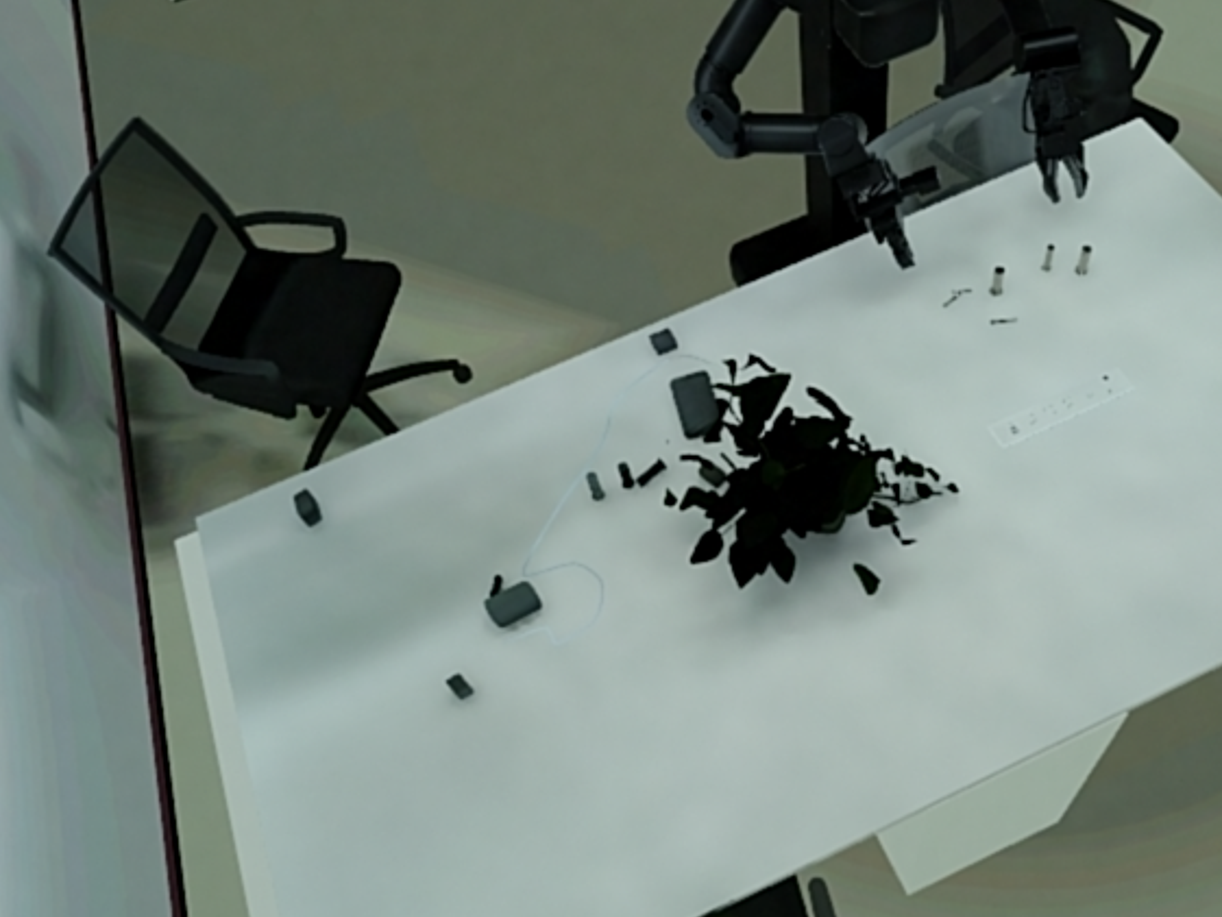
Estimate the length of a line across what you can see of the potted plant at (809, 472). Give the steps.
Real size ≈ 32.6 cm
Endpoints: (759, 574), (840, 411)
Size in pixels = √((840 - 759)² + (574 - 411)²) = 182 px
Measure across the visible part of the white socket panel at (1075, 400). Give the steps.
Real size ≈ 29.3 cm
Endpoints: (994, 437), (1126, 378)
Size in pixels = √((1126 - 994)² + (437 - 378)²) = 145 px
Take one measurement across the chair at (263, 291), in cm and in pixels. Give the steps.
Real size ≈ 55.4 cm
Endpoints: (187, 378), (330, 215)
Size in pixels = √((330 - 187)² + (378 - 215)²) = 217 px
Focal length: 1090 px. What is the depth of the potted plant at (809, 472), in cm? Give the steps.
Distance = focal length × real size / size in pixels = 1090 × 32.6 / 182 = 195.2 cm
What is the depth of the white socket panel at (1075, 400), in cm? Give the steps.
Distance = focal length × real size / size in pixels = 1090 × 29.3 / 145 = 220.3 cm
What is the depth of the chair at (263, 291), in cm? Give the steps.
Distance = focal length × real size / size in pixels = 1090 × 55.4 / 217 = 278.3 cm
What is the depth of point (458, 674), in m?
1.943
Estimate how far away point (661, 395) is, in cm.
225.2
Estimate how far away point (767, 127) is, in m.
2.078
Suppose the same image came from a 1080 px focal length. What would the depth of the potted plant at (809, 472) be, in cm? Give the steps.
Distance = focal length × real size / size in pixels = 1080 × 32.6 / 182 = 193.5 cm
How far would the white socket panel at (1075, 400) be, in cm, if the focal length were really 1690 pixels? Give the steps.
Distance = focal length × real size / size in pixels = 1690 × 29.3 / 145 = 341.5 cm
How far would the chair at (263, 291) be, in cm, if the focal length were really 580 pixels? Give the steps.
Distance = focal length × real size / size in pixels = 580 × 55.4 / 217 = 148.1 cm
